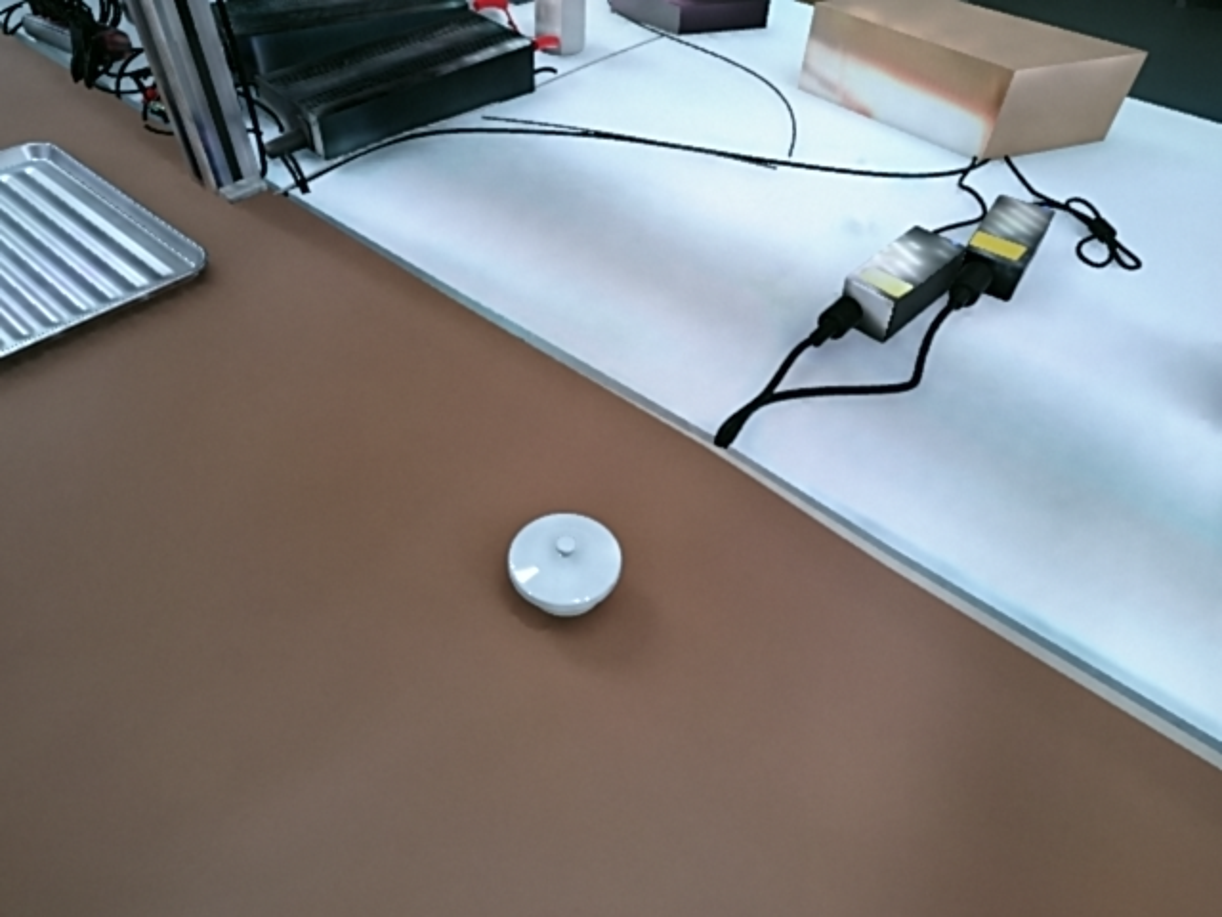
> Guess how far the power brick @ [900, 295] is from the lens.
Roughly 51.3 cm from the viewpoint.
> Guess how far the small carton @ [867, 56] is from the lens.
Roughly 75.2 cm from the viewpoint.
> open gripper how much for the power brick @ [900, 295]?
About 5.3 cm, judging by the image.
